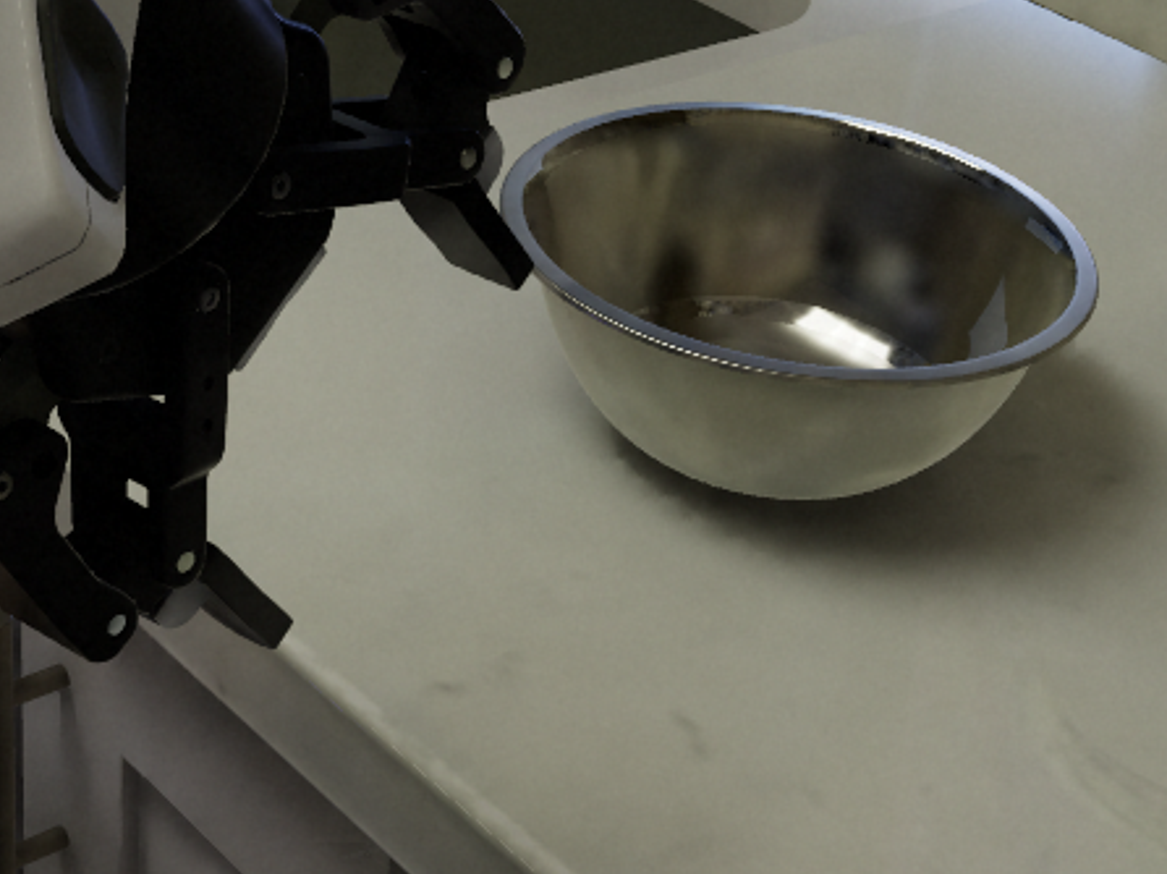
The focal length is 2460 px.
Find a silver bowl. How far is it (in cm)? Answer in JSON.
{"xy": [739, 315], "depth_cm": 90.7}
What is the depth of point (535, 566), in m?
0.775
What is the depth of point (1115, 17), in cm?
120.5
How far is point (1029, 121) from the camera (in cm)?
111.4
